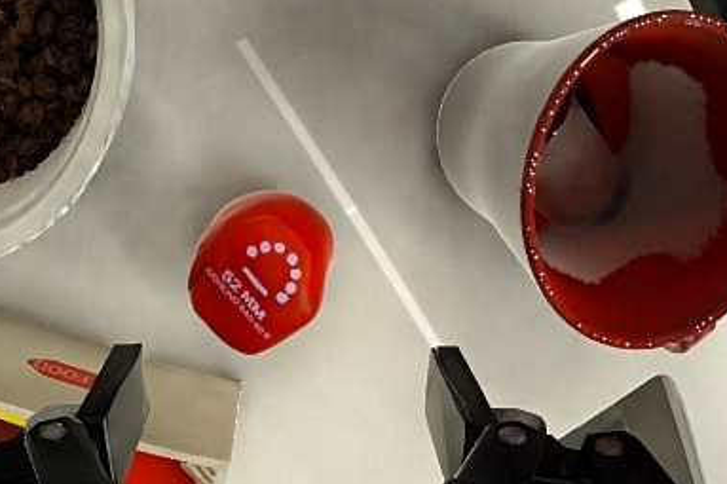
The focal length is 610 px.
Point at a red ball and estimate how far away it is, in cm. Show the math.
Location: (253, 249)
Opposite edges: (206, 324), (318, 212)
Size in the image = sqrt((318 - 206)^2 + (324 - 212)^2) = 158 px
Physical size: about 5.7 cm
Distance from the camera = focal length * physical size / size in the image = 610 * 5.7 / 158 = 22.0 cm
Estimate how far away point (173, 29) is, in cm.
22.7
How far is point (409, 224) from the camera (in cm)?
24.9
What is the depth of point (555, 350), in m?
0.27
